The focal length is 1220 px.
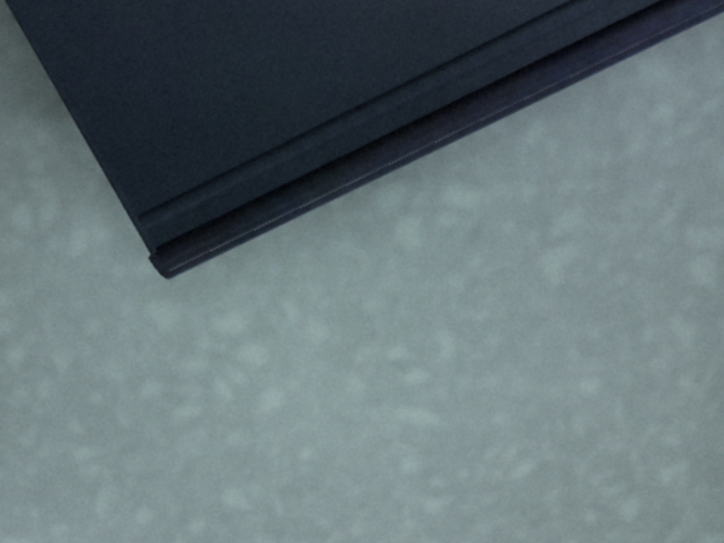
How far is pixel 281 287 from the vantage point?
154 millimetres

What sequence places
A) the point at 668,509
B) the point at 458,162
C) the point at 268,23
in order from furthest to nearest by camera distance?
the point at 668,509
the point at 458,162
the point at 268,23

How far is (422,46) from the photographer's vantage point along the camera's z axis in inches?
4.03

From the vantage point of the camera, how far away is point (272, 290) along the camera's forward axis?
0.507 feet

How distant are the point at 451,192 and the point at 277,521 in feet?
0.180

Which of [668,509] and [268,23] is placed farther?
[668,509]

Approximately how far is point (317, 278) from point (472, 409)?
0.029m

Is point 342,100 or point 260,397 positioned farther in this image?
point 260,397

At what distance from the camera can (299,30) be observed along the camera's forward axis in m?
0.102

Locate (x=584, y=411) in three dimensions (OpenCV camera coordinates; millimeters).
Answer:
(30, 19, 164)

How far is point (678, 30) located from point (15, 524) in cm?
11.6

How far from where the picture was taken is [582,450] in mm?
167

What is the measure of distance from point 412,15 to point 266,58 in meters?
0.013

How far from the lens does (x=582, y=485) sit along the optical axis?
170 mm

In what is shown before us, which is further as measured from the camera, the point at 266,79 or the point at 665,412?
the point at 665,412

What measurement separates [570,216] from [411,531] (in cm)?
5.2

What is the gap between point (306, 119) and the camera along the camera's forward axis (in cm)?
10.5

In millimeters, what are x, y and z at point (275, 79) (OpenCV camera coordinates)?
(-7, -16, 104)

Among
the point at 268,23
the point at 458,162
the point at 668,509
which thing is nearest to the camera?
the point at 268,23

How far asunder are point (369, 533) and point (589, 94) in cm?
6.9

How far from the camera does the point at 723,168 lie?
0.149 metres

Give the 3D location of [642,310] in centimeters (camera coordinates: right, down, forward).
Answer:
(3.6, 0.5, 15.7)

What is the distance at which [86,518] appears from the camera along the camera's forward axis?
17.0 cm
